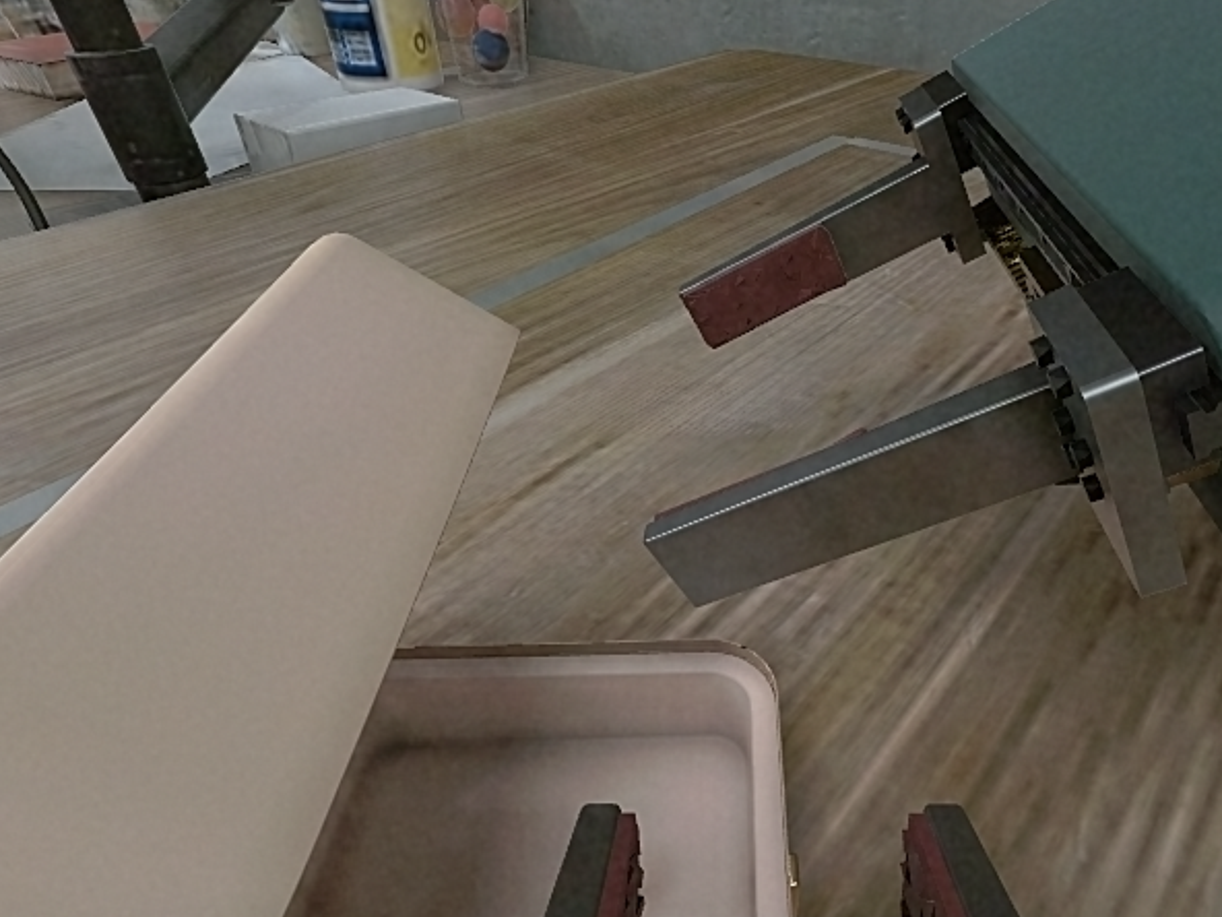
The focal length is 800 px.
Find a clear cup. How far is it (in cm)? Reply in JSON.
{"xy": [475, 17], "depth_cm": 81.3}
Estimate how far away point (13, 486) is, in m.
0.254
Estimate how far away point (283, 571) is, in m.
0.065
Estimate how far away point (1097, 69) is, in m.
0.145
